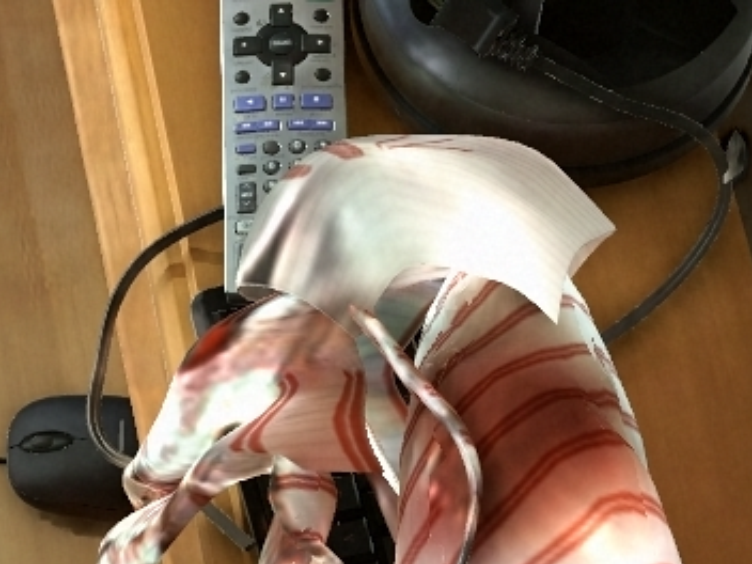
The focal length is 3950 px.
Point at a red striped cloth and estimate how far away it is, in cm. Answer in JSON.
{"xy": [522, 441], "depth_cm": 141.8}
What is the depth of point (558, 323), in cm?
146.3
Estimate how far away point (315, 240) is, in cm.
145.0
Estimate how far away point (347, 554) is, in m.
1.509
